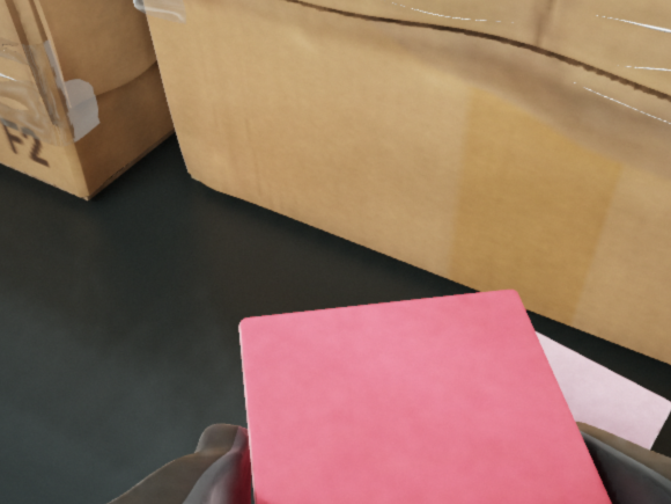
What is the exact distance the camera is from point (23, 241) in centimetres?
29.6

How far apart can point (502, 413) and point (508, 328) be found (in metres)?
0.01

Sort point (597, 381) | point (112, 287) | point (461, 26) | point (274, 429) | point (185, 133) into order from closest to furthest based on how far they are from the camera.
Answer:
point (274, 429)
point (597, 381)
point (461, 26)
point (112, 287)
point (185, 133)

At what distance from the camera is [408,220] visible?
0.26 m

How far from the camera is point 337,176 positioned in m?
0.27

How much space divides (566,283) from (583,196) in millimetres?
38

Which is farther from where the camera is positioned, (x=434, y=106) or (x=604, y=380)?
(x=434, y=106)

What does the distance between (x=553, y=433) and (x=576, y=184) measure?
0.495 ft

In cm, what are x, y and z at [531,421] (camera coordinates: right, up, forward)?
(2.1, -1.8, 7.9)

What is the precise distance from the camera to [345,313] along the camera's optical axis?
9.0 cm

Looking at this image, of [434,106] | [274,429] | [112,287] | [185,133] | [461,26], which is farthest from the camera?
[185,133]

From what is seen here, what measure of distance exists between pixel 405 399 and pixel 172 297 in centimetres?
20.5

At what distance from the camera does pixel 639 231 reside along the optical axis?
0.704 ft

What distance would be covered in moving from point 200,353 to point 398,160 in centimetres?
9.6

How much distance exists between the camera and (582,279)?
9.41 inches

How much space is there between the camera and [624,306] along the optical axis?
23.7 centimetres

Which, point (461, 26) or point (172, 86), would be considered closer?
point (461, 26)

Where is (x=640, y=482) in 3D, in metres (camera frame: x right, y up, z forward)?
(0.029, -0.022, 0.070)

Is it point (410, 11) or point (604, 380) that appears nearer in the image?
point (604, 380)

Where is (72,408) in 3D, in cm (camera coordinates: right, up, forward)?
(-8.7, -5.1, 23.8)

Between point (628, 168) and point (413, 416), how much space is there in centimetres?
14.9

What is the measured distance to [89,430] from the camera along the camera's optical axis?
23.2 centimetres

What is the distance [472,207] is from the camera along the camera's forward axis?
24.3 centimetres
